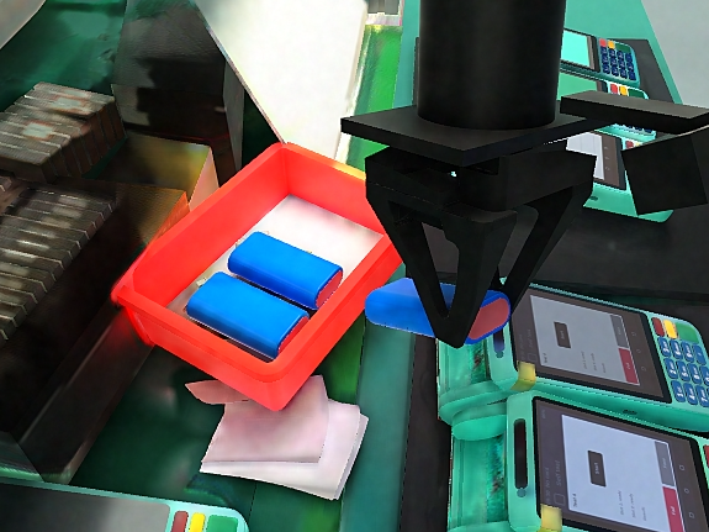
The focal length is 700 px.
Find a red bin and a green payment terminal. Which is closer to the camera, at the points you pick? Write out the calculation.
Red bin: pixel (270, 180), depth ≈ 50.5 cm
Green payment terminal: pixel (663, 483), depth ≈ 36.4 cm
Comparison: 36.4 < 50.5
Closer: green payment terminal
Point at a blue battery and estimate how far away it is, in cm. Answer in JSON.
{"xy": [316, 273], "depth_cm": 44.2}
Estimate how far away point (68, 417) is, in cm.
37.7
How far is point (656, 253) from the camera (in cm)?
53.2
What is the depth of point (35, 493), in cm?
33.8
